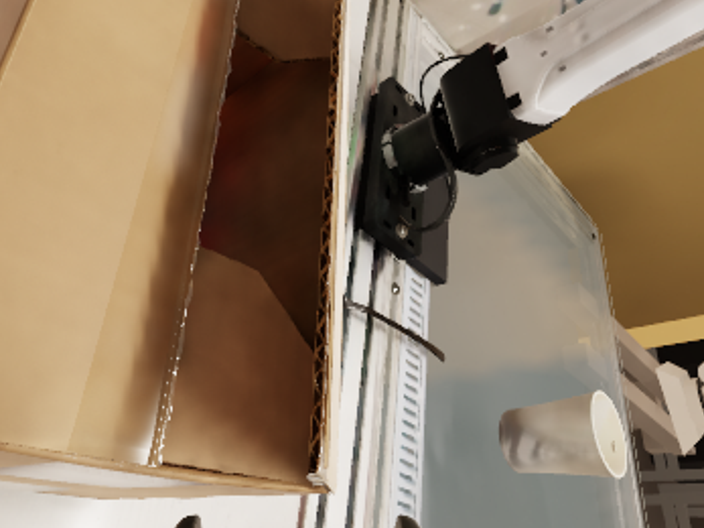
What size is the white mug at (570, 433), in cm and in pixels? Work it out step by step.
Actual size ≈ 12.2 cm
Edges: (499, 433), (622, 433)
Size in pixels = 622 - 499 = 123 px
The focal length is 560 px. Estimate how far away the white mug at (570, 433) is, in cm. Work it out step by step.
Depth = focal length · actual size / size in pixels = 560 · 12.2 / 123 = 55.5 cm
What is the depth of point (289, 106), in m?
0.290
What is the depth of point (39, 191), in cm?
14.0
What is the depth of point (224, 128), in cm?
33.7
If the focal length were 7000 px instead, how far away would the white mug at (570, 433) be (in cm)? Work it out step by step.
Depth = focal length · actual size / size in pixels = 7000 · 12.2 / 123 = 694.3 cm
